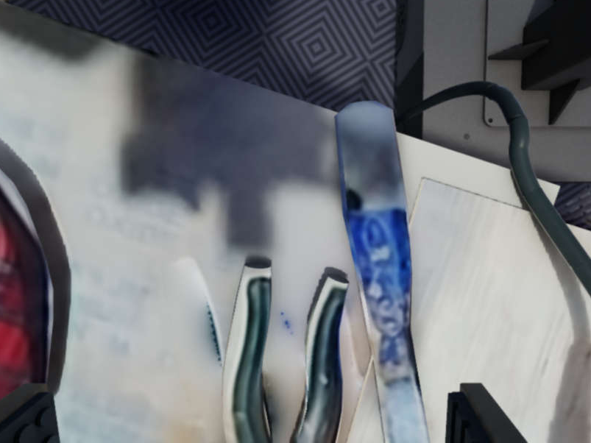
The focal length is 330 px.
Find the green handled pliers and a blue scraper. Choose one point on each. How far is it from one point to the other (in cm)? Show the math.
Green handled pliers: at (246, 349), depth ≈ 18.6 cm
Blue scraper: at (379, 262), depth ≈ 18.3 cm
Offset in the image plane ≈ 9.0 cm
Depth offset = 18.6 - 18.3 = 0.3 cm
Distance = √(offset in the image plane² + depth offset²) = √(9.0² + 0.3²) = 9.0 cm
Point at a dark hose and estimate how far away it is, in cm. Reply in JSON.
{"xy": [538, 201], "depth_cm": 18.2}
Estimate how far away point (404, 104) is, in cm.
78.7
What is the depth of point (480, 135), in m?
0.64
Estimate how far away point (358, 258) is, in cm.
18.6
